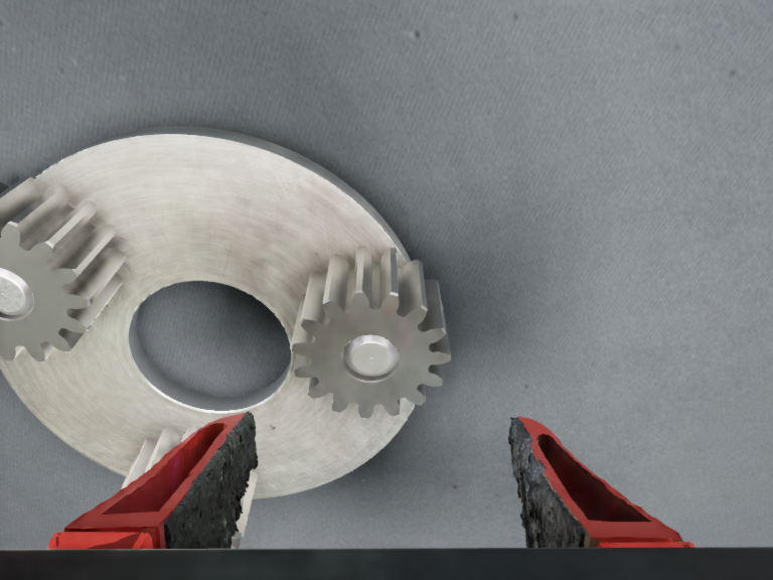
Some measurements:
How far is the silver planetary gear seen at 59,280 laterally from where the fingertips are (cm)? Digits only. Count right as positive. -7.8
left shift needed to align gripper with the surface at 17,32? yes
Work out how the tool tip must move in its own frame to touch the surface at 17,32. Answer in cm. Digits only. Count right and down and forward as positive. (-9.0, -9.3, 2.1)
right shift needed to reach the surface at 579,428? yes
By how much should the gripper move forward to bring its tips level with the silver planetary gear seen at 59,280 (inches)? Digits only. 0.2
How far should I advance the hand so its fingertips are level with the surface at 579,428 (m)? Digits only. 0.063
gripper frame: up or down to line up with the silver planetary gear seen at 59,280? up
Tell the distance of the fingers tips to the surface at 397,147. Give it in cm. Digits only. 7.2
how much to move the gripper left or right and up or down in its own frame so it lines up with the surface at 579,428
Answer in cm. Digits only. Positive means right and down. (7.0, 3.3)
